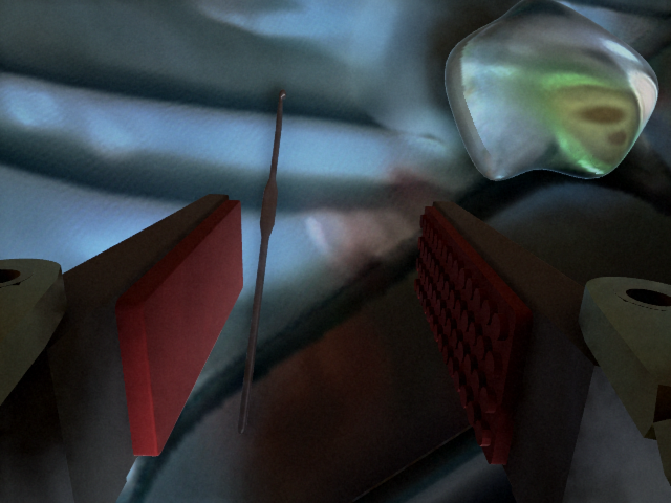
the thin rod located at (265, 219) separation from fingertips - 7.7 centimetres.
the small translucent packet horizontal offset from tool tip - 8.2 centimetres right.
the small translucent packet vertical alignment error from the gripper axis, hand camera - 3.7 centimetres up.
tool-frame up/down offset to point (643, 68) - 4.5 centimetres up.
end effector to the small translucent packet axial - 8.5 centimetres.
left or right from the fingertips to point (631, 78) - Right.
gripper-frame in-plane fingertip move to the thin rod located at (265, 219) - 2.6 centimetres left, 1.1 centimetres down.
